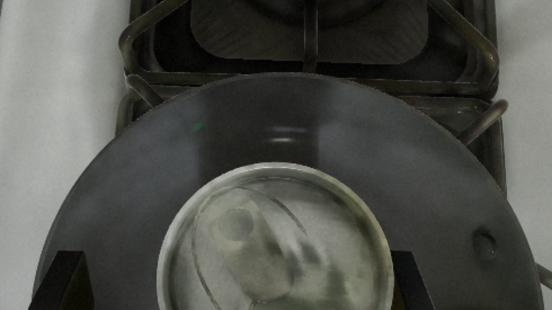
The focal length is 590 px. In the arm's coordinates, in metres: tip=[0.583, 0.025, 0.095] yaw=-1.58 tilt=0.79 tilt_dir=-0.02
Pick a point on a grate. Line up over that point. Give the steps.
Grate: pixel (496, 108)
Where the gripper would land: (246, 276)
Gap right in the picture ≈ 0.128 m
Gap up in the picture ≈ 0.087 m
Picture right, in the arm's axes = (cos(yaw), sin(yaw)) = (cos(-1.58), sin(-1.58)) = (-0.009, -1.000)
Picture up, in the arm's axes = (-sin(yaw), cos(yaw)) = (1.000, -0.009)
Move = gap right * picture right + gap up * picture up = 0.128 * (-0.009, -1.000) + 0.087 * (1.000, -0.009) = (0.086, -0.129) m
Goal = tip + move = (0.583, 0.025) + (0.086, -0.129) = (0.669, -0.104) m
Distance to move = sqrt(0.086^2 + (-0.129)^2) = 0.155 m
Lined up to begin with (within 0.02 m)? 0.155 >= 0.02, so no
